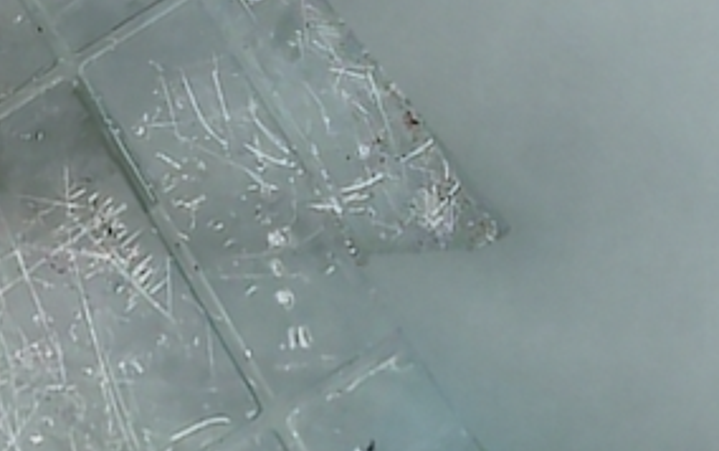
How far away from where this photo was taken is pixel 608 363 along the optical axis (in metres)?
0.363

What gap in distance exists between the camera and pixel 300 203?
378mm

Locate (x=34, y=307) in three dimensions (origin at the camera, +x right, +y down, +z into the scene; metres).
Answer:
(-0.085, 0.022, 0.378)

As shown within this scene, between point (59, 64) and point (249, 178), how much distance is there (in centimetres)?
6.2

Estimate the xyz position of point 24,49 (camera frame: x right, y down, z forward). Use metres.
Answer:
(-0.091, -0.048, 0.393)

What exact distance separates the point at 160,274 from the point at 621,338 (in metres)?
0.116

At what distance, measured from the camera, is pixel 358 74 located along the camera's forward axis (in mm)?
384

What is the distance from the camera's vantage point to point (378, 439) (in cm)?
36.3

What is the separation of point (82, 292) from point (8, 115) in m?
0.054

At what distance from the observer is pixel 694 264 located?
1.202 feet

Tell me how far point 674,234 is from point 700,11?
0.058 meters

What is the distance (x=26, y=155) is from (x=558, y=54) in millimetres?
142

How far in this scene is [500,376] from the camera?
364 mm

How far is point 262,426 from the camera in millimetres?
366

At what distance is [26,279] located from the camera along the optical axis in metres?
0.379

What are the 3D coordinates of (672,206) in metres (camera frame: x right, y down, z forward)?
(0.076, -0.005, 0.370)

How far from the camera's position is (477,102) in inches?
14.93

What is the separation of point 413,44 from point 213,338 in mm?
92
